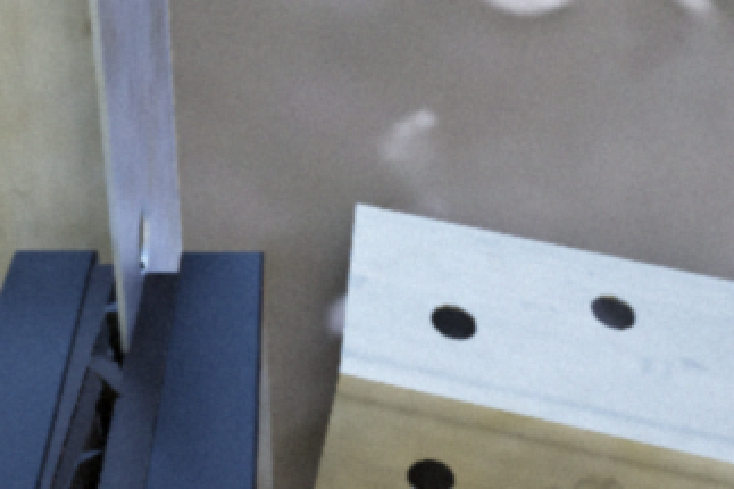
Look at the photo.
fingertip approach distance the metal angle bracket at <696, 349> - 5.7 cm
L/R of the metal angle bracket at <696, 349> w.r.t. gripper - right
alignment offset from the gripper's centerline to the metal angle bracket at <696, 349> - 5.9 cm right, 3.8 cm down
